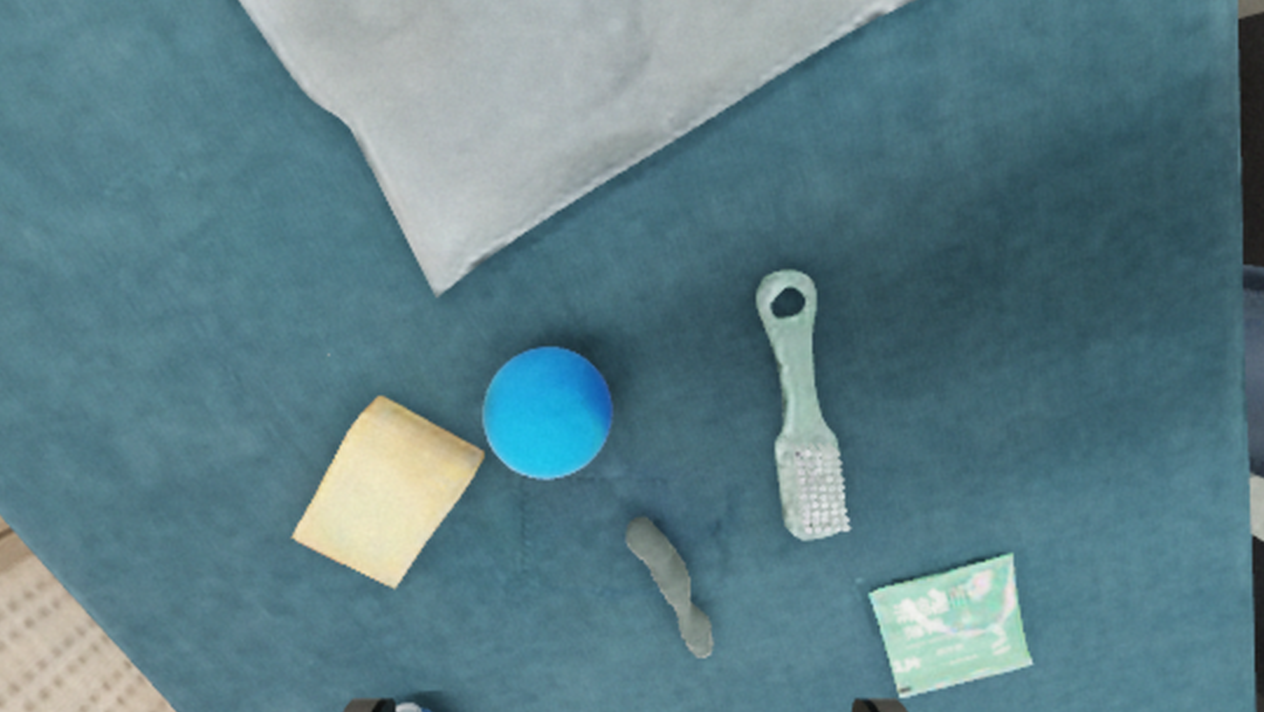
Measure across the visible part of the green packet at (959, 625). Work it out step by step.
Actual span: about 8.7 cm
Edge pixels: (885, 645), (1020, 609)
Apparent span = sqrt((1020 - 885)^2 + (645 - 609)^2) = 140 px
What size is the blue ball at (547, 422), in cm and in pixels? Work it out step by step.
Actual span: about 6.0 cm
Edge pixels: (547, 346), (547, 477)
Apparent span = 477 - 346 = 131 px
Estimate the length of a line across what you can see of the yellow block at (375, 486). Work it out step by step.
Actual span: about 6.6 cm
Edge pixels: (332, 463), (439, 522)
Apparent span = sqrt((439 - 332)^2 + (522 - 463)^2) = 122 px
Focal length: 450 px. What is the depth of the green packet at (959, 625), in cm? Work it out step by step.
Depth = focal length * actual span / apparent span = 450 * 8.7 / 140 = 28.0 cm
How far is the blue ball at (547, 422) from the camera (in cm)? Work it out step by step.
Depth = focal length * actual span / apparent span = 450 * 6.0 / 131 = 20.6 cm
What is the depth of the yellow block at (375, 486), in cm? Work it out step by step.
Depth = focal length * actual span / apparent span = 450 * 6.6 / 122 = 24.3 cm
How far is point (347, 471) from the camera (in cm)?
24.6
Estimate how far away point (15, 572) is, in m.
0.473
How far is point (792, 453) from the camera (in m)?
0.261
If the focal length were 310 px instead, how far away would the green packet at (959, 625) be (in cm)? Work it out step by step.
Depth = focal length * actual span / apparent span = 310 * 8.7 / 140 = 19.3 cm
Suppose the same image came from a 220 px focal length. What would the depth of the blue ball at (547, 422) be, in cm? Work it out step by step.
Depth = focal length * actual span / apparent span = 220 * 6.0 / 131 = 10.1 cm
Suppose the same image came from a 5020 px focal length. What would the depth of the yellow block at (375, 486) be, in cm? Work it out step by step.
Depth = focal length * actual span / apparent span = 5020 * 6.6 / 122 = 271.6 cm
